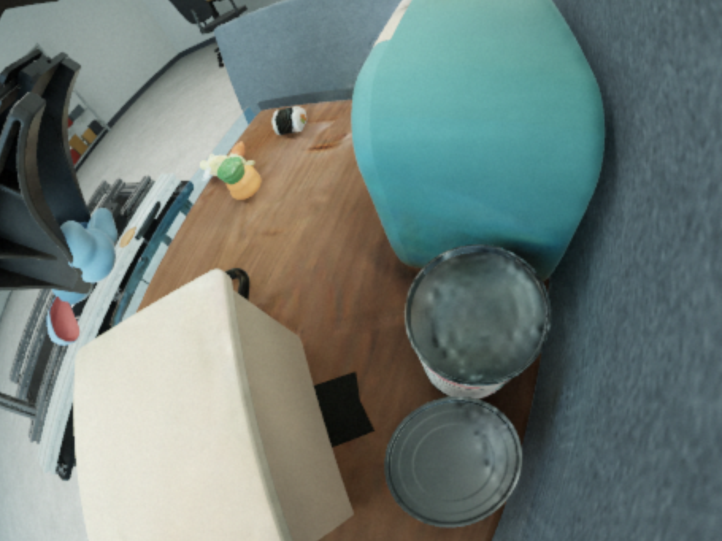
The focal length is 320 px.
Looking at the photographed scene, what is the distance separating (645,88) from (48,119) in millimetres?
268

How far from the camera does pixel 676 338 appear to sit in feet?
0.147

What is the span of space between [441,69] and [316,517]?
0.206 metres

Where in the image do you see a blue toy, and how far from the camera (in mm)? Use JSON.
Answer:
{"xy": [96, 248], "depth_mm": 137}

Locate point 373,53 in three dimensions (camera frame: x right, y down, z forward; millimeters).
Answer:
(6, -101, 125)

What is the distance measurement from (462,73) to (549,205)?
0.064 metres

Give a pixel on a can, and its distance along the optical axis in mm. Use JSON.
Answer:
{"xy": [422, 460], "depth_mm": 128}

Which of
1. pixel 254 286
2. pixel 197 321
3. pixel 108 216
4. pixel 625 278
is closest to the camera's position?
pixel 625 278

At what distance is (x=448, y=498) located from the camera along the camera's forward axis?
0.379 feet

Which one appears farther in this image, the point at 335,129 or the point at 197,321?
the point at 335,129

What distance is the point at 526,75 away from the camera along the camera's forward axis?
3.66 inches

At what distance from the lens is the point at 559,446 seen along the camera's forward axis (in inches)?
3.98

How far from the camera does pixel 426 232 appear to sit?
0.165m

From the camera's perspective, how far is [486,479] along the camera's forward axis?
0.115 meters

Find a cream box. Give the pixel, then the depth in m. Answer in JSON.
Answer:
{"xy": [229, 408], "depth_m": 0.113}

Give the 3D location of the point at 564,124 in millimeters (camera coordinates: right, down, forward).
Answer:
(73, -52, 90)

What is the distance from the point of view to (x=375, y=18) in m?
0.304

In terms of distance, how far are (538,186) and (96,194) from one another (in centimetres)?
75.2

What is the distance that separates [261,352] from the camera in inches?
6.23
